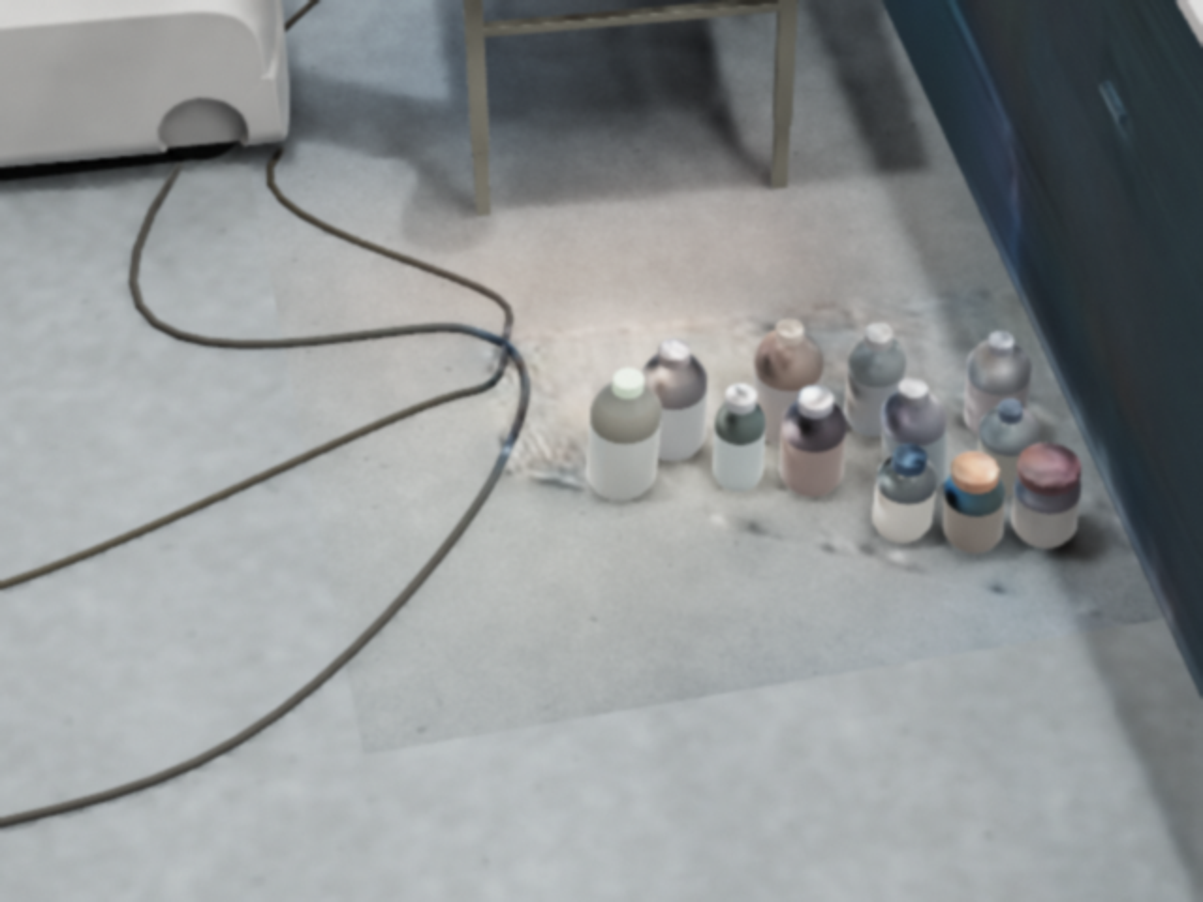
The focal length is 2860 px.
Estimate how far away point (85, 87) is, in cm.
405.7
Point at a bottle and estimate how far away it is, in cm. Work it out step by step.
Pixel: (1051, 489)
Edges: (1042, 548), (1050, 443)
Size in pixels = √((1050 - 1042)² + (548 - 443)²) = 105 px
Actual size ≈ 14.1 cm
Depth = focal length · actual size / size in pixels = 2860 · 14.1 / 105 = 384.1 cm
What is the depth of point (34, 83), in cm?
403.9
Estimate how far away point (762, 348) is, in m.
3.718
